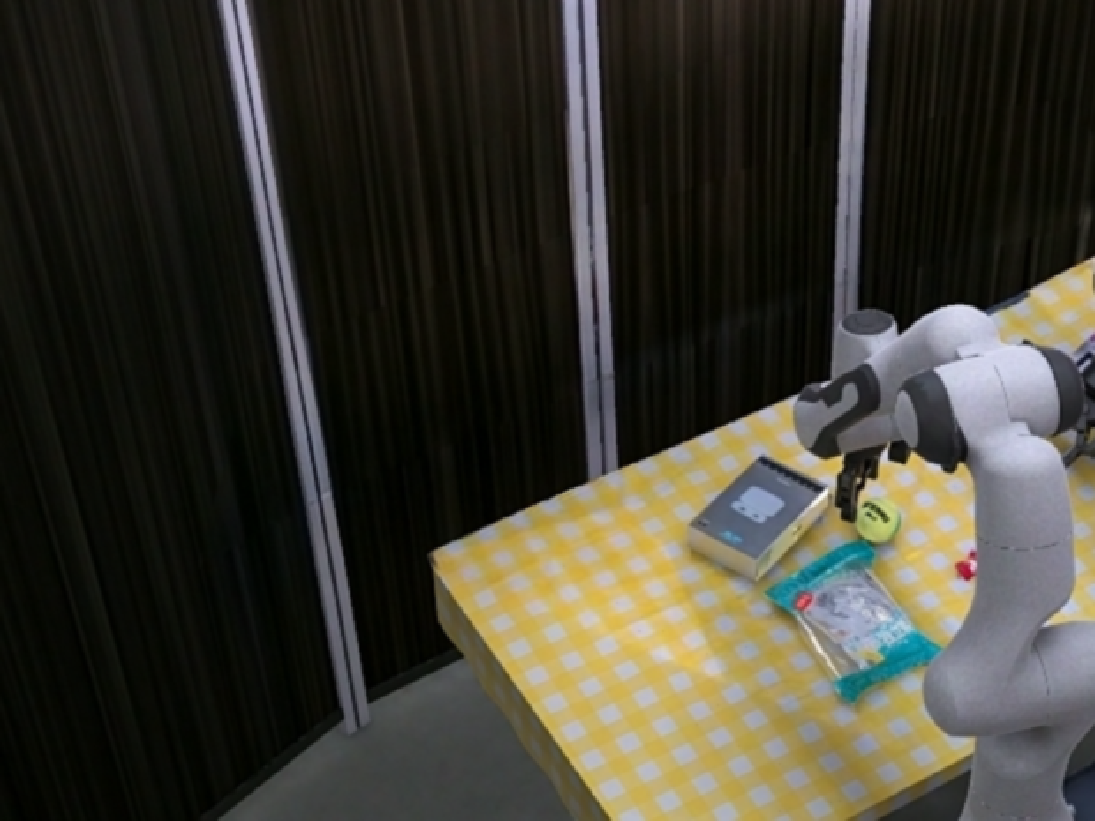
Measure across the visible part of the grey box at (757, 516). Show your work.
Actual size ≈ 12.9 cm
Endpoints: (727, 486), (789, 548)
Apparent size = √((789 − 727)² + (548 − 486)²) = 88 px
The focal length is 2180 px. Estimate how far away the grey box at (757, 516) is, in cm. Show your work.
Distance from the camera = focal length × actual size / apparent size = 2180 × 12.9 / 88 = 319.6 cm
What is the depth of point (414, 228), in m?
3.278
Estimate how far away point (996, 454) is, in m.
2.411
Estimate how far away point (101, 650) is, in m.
3.241
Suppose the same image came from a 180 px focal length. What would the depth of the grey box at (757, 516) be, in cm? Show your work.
Distance from the camera = focal length × actual size / apparent size = 180 × 12.9 / 88 = 26.4 cm
